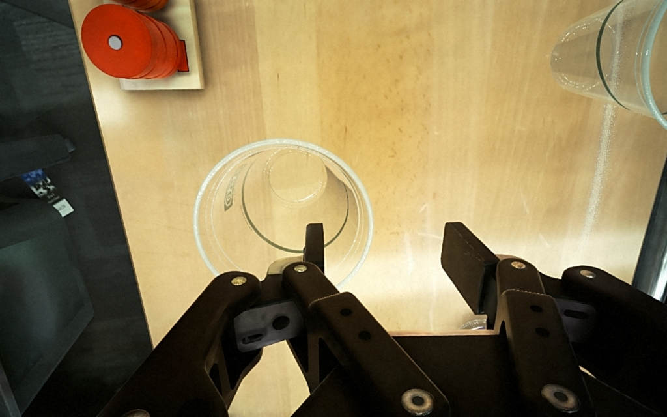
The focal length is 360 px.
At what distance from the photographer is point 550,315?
0.279 feet

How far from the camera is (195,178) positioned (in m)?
0.289

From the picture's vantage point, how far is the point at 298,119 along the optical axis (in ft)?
0.911

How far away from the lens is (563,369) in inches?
2.73

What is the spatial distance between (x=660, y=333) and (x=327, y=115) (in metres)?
0.231

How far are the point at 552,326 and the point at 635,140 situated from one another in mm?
302

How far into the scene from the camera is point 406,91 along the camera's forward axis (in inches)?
10.81

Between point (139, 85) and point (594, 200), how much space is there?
37.1cm

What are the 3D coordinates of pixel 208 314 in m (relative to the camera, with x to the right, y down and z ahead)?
(-0.031, 0.026, 0.090)

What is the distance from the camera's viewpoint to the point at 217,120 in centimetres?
27.5

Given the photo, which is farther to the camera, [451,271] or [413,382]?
[451,271]

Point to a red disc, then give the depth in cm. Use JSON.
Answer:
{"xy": [114, 20], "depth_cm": 19.4}

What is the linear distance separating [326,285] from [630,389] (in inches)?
3.34

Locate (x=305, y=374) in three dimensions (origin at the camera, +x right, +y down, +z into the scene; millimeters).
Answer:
(-8, 47, 103)

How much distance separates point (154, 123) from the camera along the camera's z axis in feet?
0.897

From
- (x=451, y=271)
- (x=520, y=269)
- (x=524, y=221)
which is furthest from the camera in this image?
(x=524, y=221)

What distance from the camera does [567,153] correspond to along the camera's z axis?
0.974 feet

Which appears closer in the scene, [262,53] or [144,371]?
[144,371]
